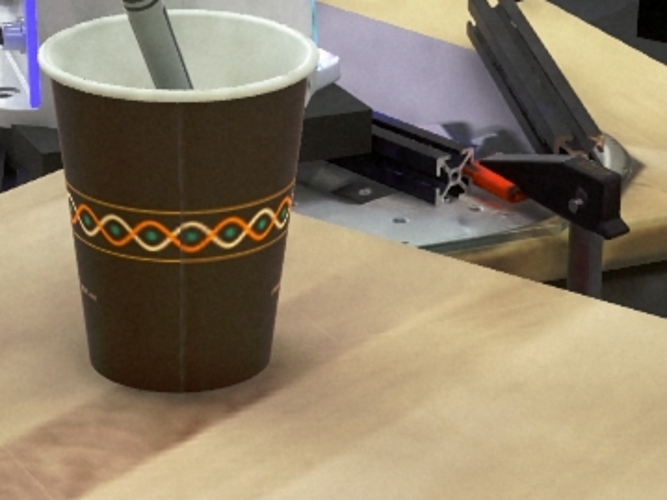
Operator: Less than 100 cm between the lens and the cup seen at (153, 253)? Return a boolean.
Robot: True
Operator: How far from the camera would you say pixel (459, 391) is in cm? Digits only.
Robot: 84.7
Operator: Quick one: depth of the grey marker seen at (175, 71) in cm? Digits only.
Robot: 81.9
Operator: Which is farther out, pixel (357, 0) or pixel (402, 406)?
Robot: pixel (357, 0)
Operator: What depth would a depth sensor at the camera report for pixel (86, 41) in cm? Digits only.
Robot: 85.2
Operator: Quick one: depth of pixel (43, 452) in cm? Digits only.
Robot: 79.9
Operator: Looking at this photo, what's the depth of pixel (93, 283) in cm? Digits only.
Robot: 83.4
